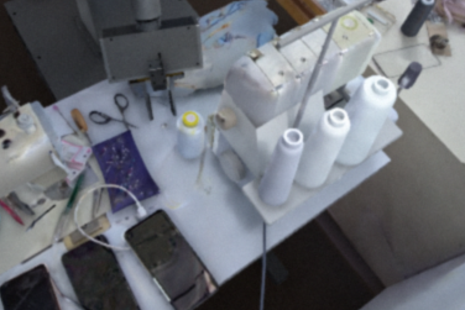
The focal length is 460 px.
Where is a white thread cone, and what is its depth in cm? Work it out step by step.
Pixel: (320, 145)
Endpoints: (306, 140), (337, 155)
Apparent size = √((337 - 306)² + (155 - 140)²) = 34 px
True size ≈ 4.5 cm
Distance from the camera = focal length × true size / apparent size = 460 × 4.5 / 34 = 60.9 cm
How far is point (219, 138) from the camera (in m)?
0.802
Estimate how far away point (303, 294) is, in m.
1.470
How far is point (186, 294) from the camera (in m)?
0.723
